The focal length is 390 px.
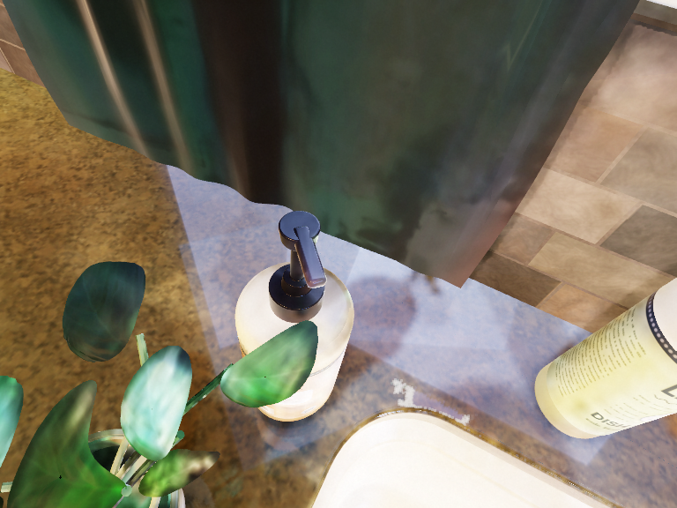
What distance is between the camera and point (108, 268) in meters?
0.203

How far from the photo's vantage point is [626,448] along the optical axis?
1.020 feet

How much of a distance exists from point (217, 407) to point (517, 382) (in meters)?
0.246

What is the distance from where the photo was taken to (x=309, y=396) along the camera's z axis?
0.817 feet

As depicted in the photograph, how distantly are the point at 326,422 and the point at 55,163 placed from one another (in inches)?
15.49

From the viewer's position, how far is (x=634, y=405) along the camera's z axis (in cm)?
24.5

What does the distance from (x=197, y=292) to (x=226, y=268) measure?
3.4 cm

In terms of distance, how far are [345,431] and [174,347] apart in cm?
17.1

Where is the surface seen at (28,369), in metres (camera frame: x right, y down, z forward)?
(-0.234, 0.088, 0.297)

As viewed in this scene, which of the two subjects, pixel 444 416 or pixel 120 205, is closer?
pixel 444 416

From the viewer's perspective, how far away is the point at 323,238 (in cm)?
40.4

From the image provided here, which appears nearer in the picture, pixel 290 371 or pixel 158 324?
pixel 290 371

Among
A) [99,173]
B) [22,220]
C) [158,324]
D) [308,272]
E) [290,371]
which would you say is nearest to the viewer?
[308,272]

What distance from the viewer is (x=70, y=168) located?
1.388ft

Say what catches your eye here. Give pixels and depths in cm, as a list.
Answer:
- small plant (65, 482): 14.7 cm

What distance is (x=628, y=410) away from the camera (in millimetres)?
251

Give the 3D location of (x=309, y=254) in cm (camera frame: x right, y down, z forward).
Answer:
(-1.1, 0.0, 15.6)

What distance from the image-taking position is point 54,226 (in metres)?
0.377
